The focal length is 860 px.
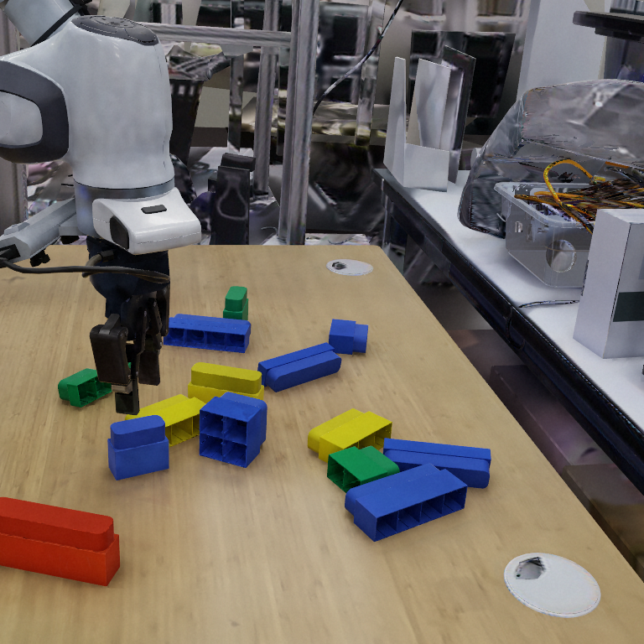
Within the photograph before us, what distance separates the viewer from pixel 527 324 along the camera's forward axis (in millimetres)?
1375

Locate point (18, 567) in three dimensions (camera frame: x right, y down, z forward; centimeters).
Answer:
(-29.2, 23.5, 82.0)

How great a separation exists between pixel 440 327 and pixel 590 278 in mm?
270

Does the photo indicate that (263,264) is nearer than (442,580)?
No

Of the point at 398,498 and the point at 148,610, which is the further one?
the point at 398,498

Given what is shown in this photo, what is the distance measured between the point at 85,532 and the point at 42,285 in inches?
31.77

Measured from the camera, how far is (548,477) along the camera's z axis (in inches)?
40.56

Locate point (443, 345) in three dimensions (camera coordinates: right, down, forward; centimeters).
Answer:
(19.4, 3.7, 137.3)

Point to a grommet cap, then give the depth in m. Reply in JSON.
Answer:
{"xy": [548, 589], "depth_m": 0.838}

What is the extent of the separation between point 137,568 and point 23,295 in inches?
29.83

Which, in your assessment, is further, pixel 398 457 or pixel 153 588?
pixel 398 457

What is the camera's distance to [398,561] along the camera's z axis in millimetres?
868

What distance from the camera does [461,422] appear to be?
114.3 centimetres

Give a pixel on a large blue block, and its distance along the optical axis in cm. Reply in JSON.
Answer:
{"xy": [225, 435], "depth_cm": 101.0}

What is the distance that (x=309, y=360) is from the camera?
1.224m

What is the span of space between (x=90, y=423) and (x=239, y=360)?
0.875ft

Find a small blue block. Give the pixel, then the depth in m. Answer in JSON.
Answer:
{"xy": [132, 456], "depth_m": 0.966}

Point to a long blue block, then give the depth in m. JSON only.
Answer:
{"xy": [323, 366], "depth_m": 1.229}

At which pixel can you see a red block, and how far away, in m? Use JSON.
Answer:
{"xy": [92, 550], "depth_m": 0.795}

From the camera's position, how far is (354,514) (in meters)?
0.917

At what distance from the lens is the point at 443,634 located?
30.58 inches

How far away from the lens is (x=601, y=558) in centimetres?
89.2
